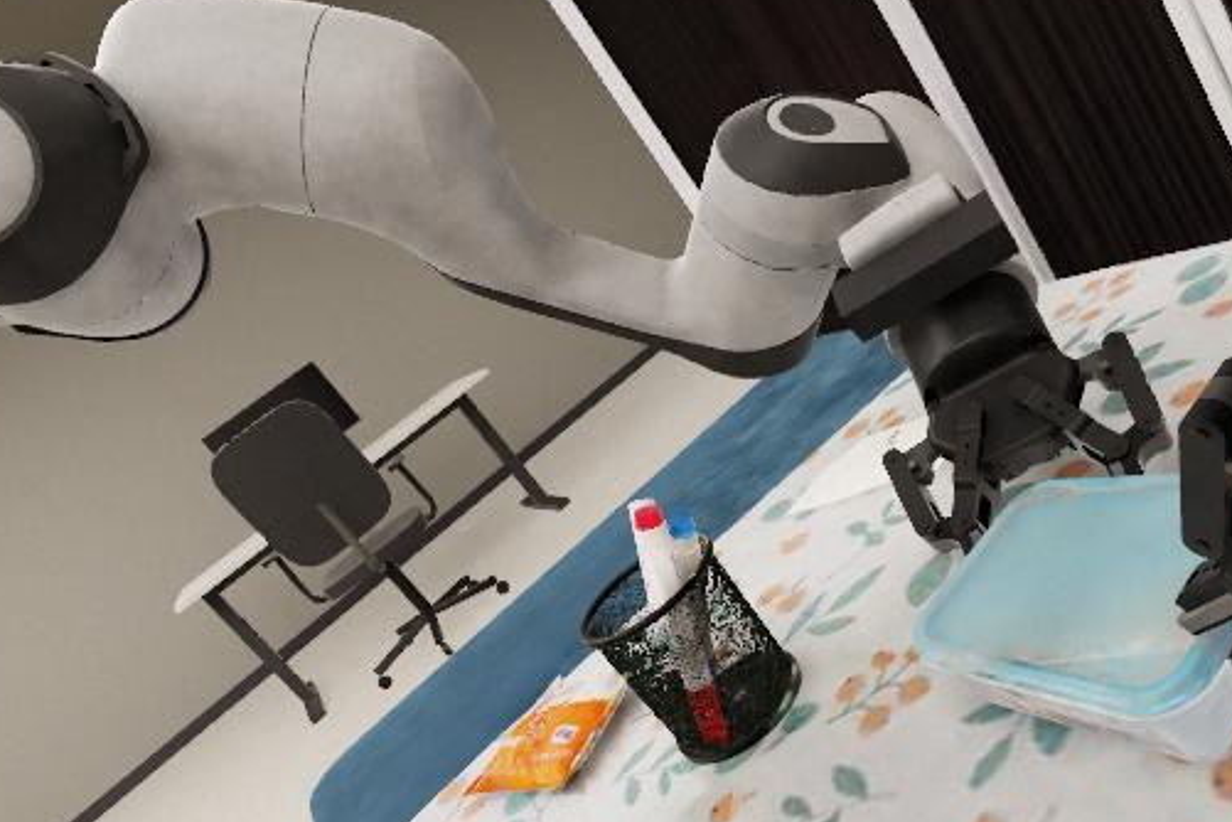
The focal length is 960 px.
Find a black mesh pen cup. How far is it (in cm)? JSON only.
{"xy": [753, 722], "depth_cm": 52.2}
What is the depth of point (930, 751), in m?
0.43
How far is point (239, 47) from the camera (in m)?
0.47
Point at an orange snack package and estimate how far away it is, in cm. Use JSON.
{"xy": [549, 744], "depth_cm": 62.3}
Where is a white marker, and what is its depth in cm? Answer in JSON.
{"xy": [665, 574], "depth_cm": 49.3}
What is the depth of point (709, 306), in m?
0.60
